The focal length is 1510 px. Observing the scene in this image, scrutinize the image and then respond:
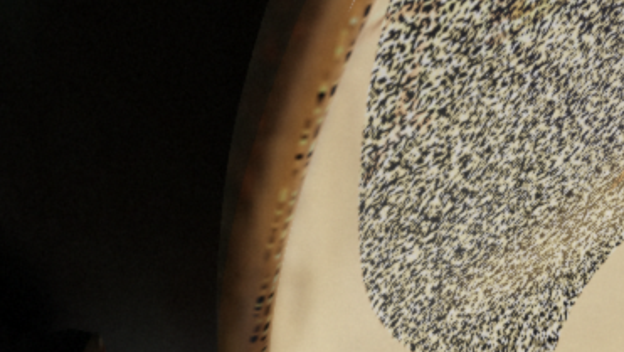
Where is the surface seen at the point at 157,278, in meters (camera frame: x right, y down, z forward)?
(-0.016, 0.011, 0.154)

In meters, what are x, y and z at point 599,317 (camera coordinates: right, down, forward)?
(0.045, 0.022, 0.237)

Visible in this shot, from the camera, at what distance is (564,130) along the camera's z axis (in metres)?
0.19

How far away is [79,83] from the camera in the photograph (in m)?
0.12

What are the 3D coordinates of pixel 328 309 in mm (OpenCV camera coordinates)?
(2, 15, 166)

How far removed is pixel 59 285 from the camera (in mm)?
142

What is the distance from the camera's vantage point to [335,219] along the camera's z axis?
0.504 ft

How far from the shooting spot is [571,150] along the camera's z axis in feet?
0.63

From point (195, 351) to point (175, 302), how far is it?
1.4 cm

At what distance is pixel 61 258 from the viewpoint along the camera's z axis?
0.14m

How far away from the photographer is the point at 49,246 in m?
0.14

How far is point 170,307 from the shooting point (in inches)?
6.33

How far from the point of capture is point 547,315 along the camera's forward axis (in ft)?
0.75
